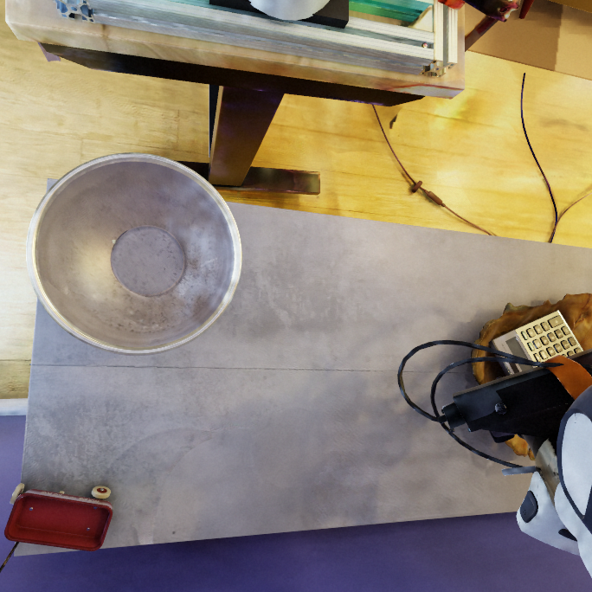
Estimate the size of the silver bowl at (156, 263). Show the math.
True size ≈ 20.0 cm
Edge pixels: (134, 152), (134, 355)
Size in the image = 355 − 152 = 203 px
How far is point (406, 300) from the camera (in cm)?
55.6
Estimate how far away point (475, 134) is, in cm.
149.1
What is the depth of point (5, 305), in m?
1.084
